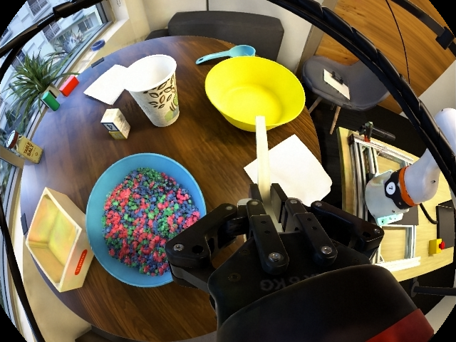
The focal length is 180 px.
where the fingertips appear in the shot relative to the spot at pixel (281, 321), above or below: above
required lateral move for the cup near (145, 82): left
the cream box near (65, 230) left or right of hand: left
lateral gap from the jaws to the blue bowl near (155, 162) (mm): 134 to the left
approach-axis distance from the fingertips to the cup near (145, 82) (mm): 155
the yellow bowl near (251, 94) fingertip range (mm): 255
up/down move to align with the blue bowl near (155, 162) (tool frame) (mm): 10 up
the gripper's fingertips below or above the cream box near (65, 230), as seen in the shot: above
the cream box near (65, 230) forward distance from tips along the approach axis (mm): 30
